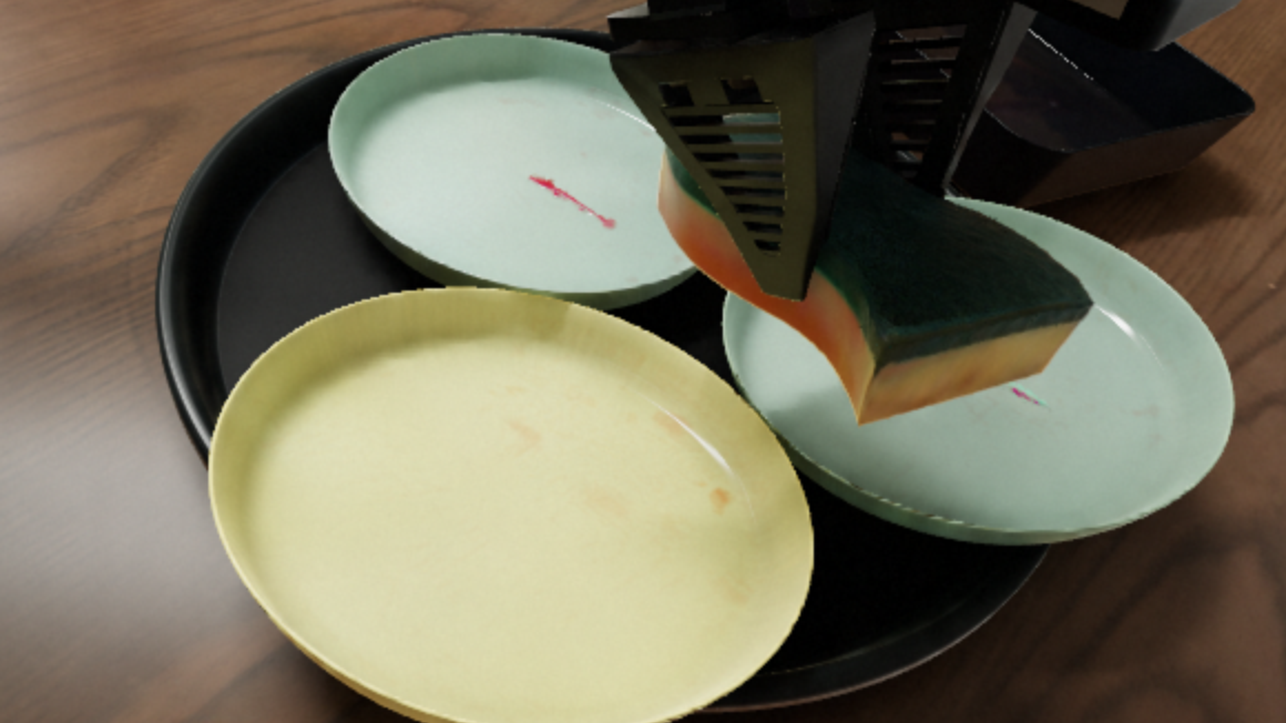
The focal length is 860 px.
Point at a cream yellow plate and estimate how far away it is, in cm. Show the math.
Pixel: (409, 466)
Edge pixels: (217, 419), (800, 613)
Apparent size = sqrt((800 - 217)^2 + (613 - 419)^2) = 614 px
True size ≈ 18.3 cm
Depth = focal length * true size / apparent size = 860 * 18.3 / 614 = 25.6 cm
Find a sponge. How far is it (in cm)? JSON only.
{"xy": [932, 300], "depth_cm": 21.8}
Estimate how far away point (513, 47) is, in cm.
43.3
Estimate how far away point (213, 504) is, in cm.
22.8
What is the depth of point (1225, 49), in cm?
61.9
